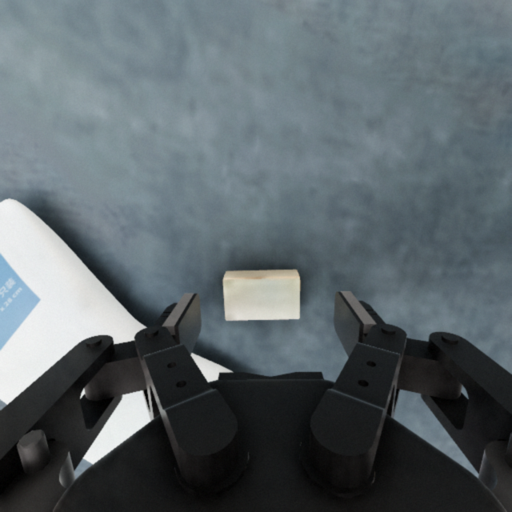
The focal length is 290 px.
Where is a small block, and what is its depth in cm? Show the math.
Position in the image: (257, 301)
Edges: (224, 295), (299, 294)
Apparent size = √((299 - 224)² + (295 - 294)²) = 75 px
Actual size ≈ 4.0 cm
Distance from the camera = focal length · actual size / apparent size = 290 · 4.0 / 75 = 15.5 cm
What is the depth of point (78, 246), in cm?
16.4
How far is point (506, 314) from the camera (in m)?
0.170
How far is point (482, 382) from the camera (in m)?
0.077
